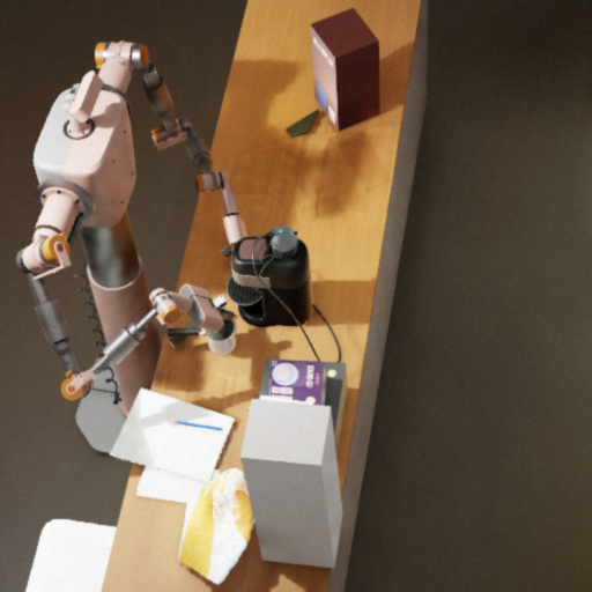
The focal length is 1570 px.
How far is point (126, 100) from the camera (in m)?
4.586
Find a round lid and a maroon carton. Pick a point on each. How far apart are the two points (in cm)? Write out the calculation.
Round lid: pixel (287, 248), depth ≈ 447.3 cm
Maroon carton: pixel (342, 35), depth ≈ 494.0 cm
Offset in the image plane ≈ 70.3 cm
Depth offset = 494.0 - 447.3 = 46.7 cm
Straight-line distance = sqrt(offset in the image plane^2 + depth offset^2) = sqrt(70.3^2 + 46.7^2) = 84.4 cm
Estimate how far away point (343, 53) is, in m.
4.892
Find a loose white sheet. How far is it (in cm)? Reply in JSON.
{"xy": [160, 480], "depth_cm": 443.0}
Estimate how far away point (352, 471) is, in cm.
503.8
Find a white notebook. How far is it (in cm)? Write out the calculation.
Position in the image: (155, 428)
Opposite edges: (126, 422), (220, 452)
Size in the image = sqrt((220 - 126)^2 + (452 - 422)^2) = 99 px
Physical size ≈ 29.7 cm
Distance from the camera = focal length * physical size / size in the image = 1570 * 29.7 / 99 = 471.0 cm
